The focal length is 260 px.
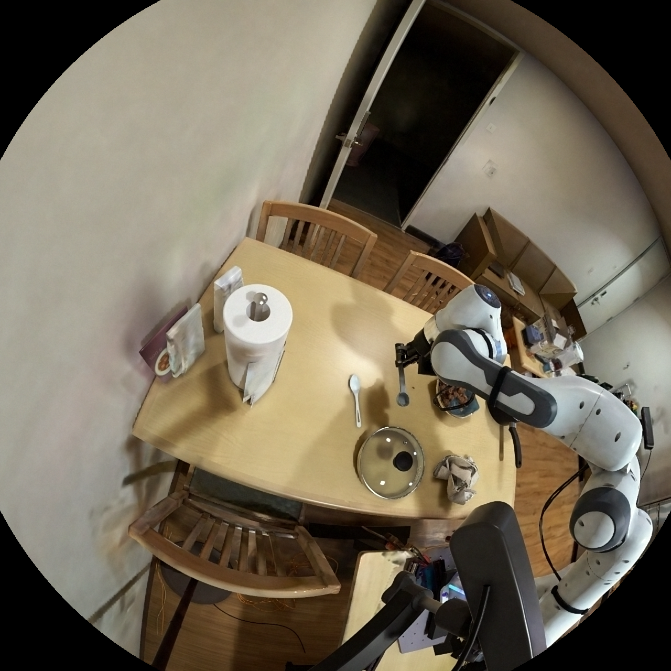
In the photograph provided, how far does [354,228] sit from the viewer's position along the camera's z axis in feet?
3.20

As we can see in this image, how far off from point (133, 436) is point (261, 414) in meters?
0.38

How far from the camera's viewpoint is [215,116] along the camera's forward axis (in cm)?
35.9

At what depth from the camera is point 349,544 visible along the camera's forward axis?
3.660 feet

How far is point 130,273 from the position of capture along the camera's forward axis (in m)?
0.36

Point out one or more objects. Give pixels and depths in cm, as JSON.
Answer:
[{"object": "wooden chair", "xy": [432, 266], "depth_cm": 105.3}, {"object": "paper towel roll", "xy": [259, 360], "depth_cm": 46.4}, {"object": "glass lid", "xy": [394, 474], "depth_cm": 59.8}]

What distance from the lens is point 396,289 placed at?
2.18 m

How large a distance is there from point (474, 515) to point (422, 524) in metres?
1.68

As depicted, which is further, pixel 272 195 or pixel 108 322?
pixel 272 195

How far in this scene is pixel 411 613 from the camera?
11.0 centimetres

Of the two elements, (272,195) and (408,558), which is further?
(272,195)

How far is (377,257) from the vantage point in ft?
7.56

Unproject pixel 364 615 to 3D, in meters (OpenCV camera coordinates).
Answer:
(0.076, 0.735, 0.395)

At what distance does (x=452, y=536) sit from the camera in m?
0.09

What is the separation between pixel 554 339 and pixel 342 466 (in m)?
2.13

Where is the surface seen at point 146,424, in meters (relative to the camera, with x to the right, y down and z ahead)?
(-0.465, 0.219, 0.498)

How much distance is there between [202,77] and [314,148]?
1.35 meters

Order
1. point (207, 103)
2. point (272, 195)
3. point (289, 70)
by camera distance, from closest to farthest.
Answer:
point (207, 103) → point (289, 70) → point (272, 195)
